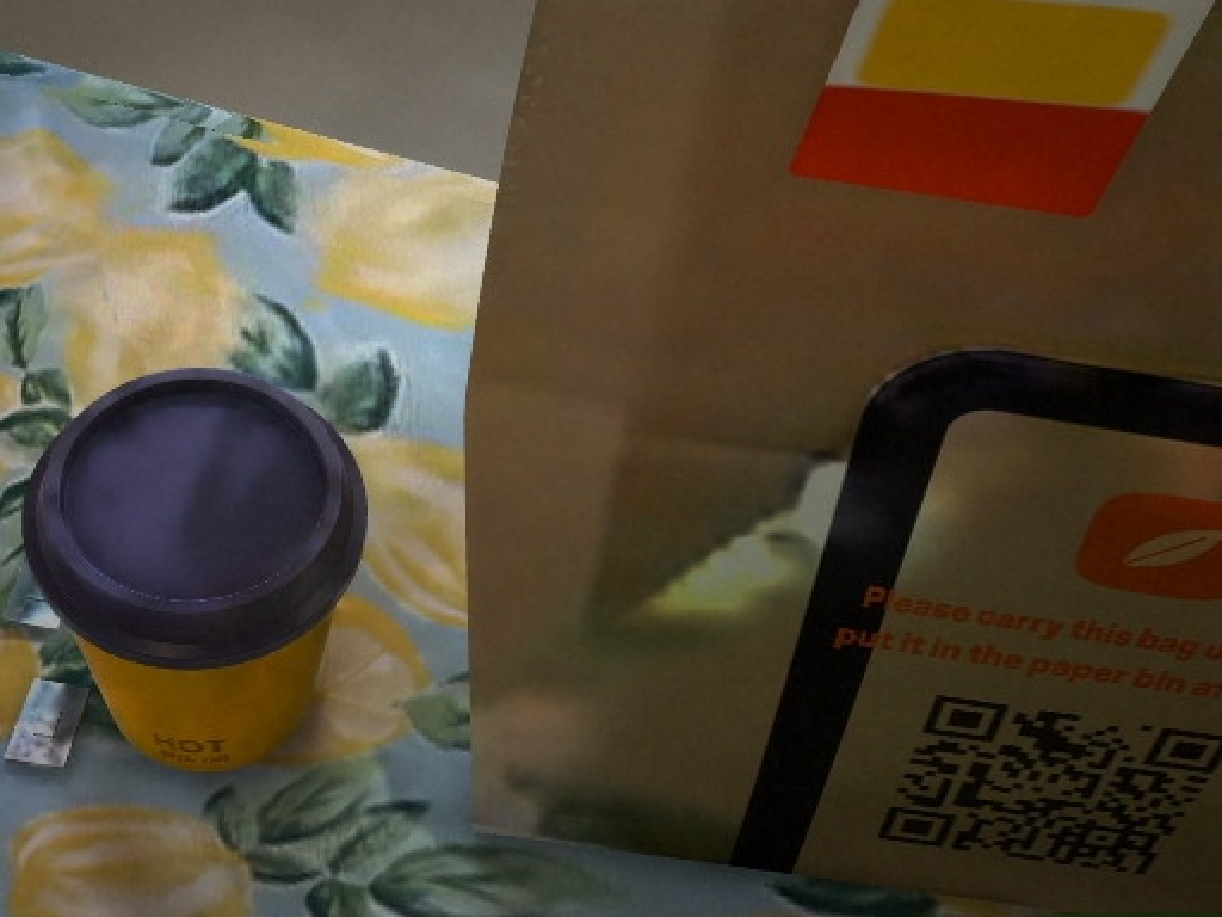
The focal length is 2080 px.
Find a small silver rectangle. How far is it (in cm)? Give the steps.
Location: (56, 703)
Edge pixels: (33, 766), (61, 683)
Size in the image = √((61 − 33)² + (766 − 683)²) = 88 px
Real size ≈ 2.8 cm
Distance from the camera = focal length × real size / size in the image = 2080 × 2.8 / 88 = 66.2 cm
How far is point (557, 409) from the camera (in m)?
0.486
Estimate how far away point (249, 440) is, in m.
0.576
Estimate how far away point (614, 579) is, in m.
0.539
